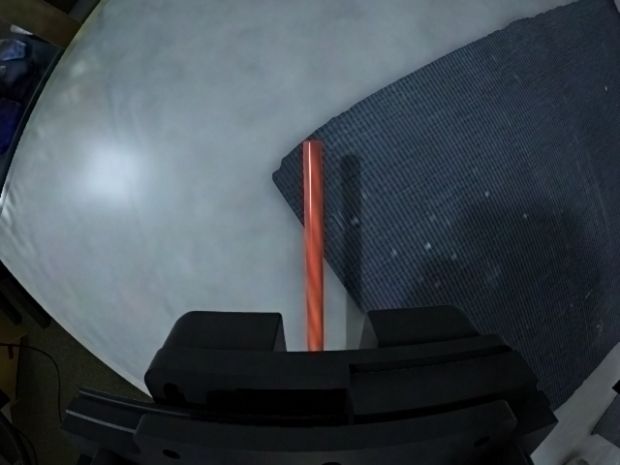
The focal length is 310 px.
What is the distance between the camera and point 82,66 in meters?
0.151

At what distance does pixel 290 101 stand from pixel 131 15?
136 millimetres

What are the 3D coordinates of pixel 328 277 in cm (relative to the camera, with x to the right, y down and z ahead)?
(1.1, 2.6, 17.6)

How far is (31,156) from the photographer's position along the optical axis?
0.516 ft

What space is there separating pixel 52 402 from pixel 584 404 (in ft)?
6.376

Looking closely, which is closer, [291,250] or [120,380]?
[291,250]

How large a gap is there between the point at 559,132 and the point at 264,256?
23.0cm

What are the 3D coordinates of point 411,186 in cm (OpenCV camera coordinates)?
(5.8, -2.6, 16.8)

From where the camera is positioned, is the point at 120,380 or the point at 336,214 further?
the point at 120,380

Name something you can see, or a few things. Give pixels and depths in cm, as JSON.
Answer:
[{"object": "red straw", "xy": [312, 147], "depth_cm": 13.2}]

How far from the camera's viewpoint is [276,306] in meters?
0.177

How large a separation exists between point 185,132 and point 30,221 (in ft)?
0.488

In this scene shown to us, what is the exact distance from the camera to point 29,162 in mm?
158

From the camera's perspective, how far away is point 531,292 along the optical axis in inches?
7.11

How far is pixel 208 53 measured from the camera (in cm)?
15.6

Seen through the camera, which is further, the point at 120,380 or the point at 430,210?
the point at 120,380

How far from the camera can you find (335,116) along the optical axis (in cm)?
16.4

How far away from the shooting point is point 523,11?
15.5 cm
